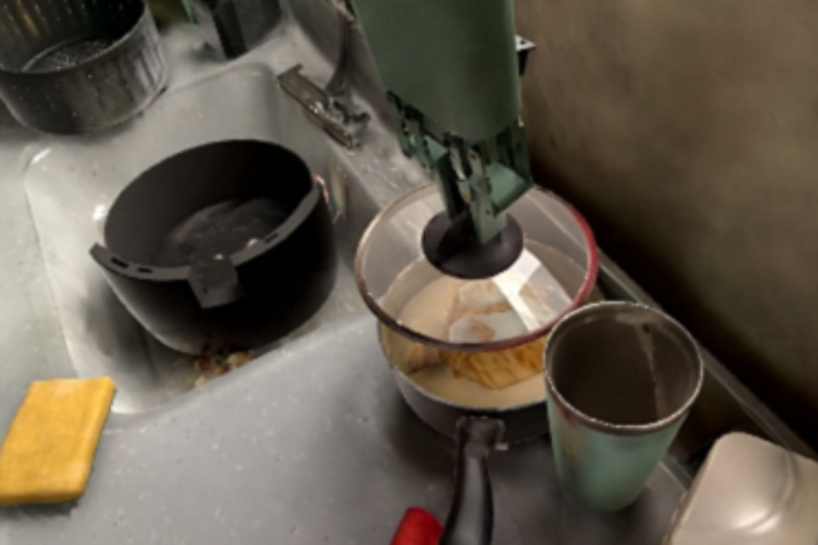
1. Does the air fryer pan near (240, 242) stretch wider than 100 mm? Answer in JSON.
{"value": true}
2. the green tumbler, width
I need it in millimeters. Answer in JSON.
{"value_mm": 78}
